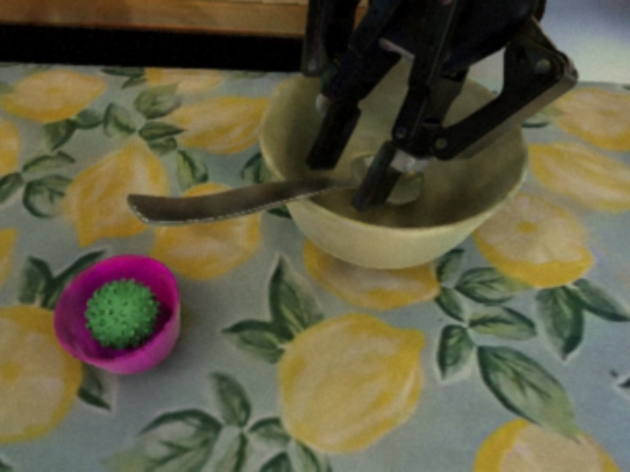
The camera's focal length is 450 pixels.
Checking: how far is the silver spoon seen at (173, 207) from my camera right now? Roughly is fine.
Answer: It's roughly 16 centimetres from the lens.
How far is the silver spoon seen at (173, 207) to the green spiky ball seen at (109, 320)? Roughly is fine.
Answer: About 9 centimetres.
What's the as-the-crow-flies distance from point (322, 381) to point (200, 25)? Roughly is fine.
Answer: Estimated: 30 centimetres.
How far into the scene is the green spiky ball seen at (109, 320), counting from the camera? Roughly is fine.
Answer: The depth is 21 centimetres.
